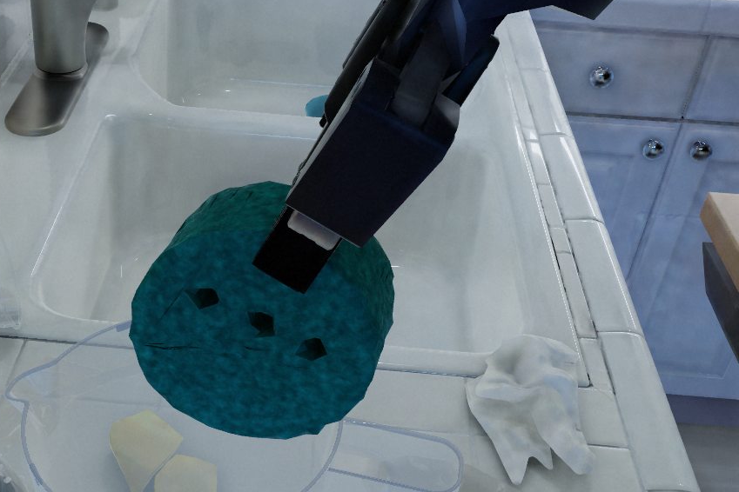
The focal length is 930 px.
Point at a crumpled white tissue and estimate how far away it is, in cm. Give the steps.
Position in the image: (546, 393)
Endpoints: (475, 416), (577, 399)
Span in the image = √((577 - 475)² + (416 - 399)²) = 103 px
True span ≈ 7.4 cm
Depth = focal length × true span / span in the image = 930 × 7.4 / 103 = 66.8 cm
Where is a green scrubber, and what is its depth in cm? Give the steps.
Position in the image: (251, 327)
Endpoints: (161, 253), (371, 380)
Span in the image = √((371 - 161)² + (380 - 253)²) = 245 px
True span ≈ 8.7 cm
Depth = focal length × true span / span in the image = 930 × 8.7 / 245 = 33.0 cm
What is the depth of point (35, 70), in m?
1.037
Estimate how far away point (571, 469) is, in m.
0.640
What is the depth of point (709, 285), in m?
0.965
